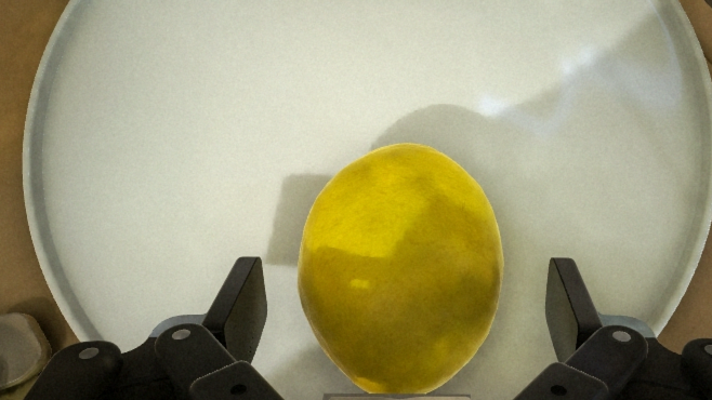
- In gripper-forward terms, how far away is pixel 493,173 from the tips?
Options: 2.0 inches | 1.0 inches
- 2.0 inches
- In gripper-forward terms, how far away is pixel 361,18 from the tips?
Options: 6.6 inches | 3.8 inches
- 3.8 inches
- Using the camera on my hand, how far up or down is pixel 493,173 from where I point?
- Up: 0.5 inches
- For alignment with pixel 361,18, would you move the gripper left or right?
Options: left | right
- left
